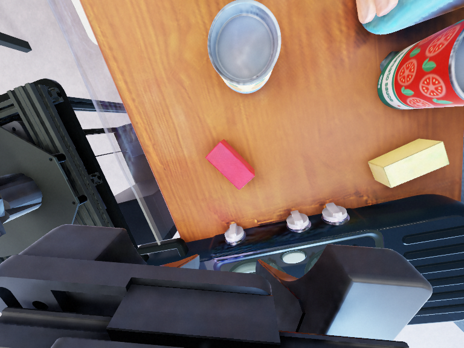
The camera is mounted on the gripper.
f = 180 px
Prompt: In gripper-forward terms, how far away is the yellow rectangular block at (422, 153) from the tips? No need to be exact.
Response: 9 cm

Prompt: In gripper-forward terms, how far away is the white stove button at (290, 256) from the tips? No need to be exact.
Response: 6 cm

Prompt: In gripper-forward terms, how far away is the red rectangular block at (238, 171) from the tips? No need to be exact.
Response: 10 cm

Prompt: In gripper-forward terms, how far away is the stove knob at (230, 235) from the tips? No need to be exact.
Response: 8 cm

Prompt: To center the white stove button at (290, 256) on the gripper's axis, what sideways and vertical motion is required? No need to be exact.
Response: 8 cm right / 7 cm down

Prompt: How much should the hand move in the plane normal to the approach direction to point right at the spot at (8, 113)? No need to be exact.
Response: 35 cm left / 10 cm up

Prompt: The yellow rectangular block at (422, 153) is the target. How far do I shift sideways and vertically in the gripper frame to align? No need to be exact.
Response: 21 cm right / 7 cm up

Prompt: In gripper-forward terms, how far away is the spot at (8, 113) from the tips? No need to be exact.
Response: 17 cm

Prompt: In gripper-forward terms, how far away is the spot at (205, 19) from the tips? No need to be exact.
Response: 15 cm

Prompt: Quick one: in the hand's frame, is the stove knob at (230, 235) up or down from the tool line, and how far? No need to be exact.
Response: 5 cm down

